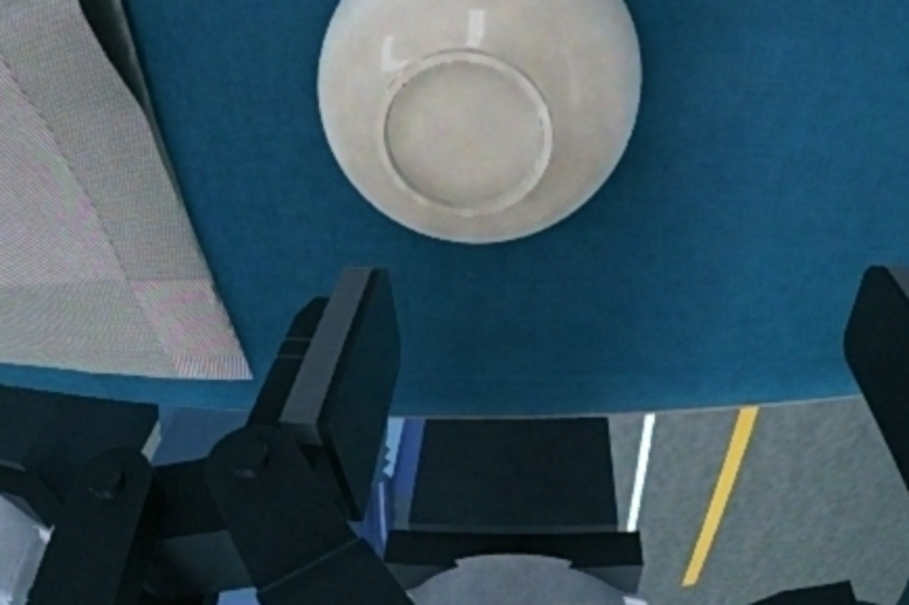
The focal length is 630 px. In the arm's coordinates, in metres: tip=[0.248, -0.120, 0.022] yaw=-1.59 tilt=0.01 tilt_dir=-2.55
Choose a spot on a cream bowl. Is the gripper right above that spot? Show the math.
Cream bowl: pixel (520, 61)
Where the gripper would land: (597, 120)
Gap right in the picture ≈ -0.021 m
Gap up in the picture ≈ 0.020 m
Picture right, in the arm's axes = (cos(yaw), sin(yaw)) = (cos(-1.59), sin(-1.59)) = (-0.019, -1.000)
Picture up, in the arm's axes = (-sin(yaw), cos(yaw)) = (1.000, -0.019)
Move = gap right × picture right + gap up × picture up = -0.021 × (-0.019, -1.000) + 0.020 × (1.000, -0.019) = (0.020, 0.021) m
Goal = tip + move = (0.248, -0.120) + (0.020, 0.021) = (0.268, -0.099) m
Distance to move = √(0.020² + 0.021²) = 0.029 m
Lined up (within 0.02 m)? 0.029 ≥ 0.02, so no
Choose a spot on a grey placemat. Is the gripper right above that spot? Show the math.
Grey placemat: pixel (15, 165)
Where the gripper would land: (597, 120)
Gap right in the picture ≈ -0.271 m
Gap up in the picture ≈ -0.023 m
Picture right, in the arm's axes = (cos(yaw), sin(yaw)) = (cos(-1.59), sin(-1.59)) = (-0.019, -1.000)
Picture up, in the arm's axes = (-sin(yaw), cos(yaw)) = (1.000, -0.019)
Move = gap right × picture right + gap up × picture up = -0.271 × (-0.019, -1.000) + (-0.023) × (1.000, -0.019) = (-0.018, 0.271) m
Goal = tip + move = (0.248, -0.120) + (-0.018, 0.271) = (0.230, 0.151) m
Distance to move = √((-0.018)² + 0.271²) = 0.272 m
Lined up (within 0.02 m)? 0.272 ≥ 0.02, so no
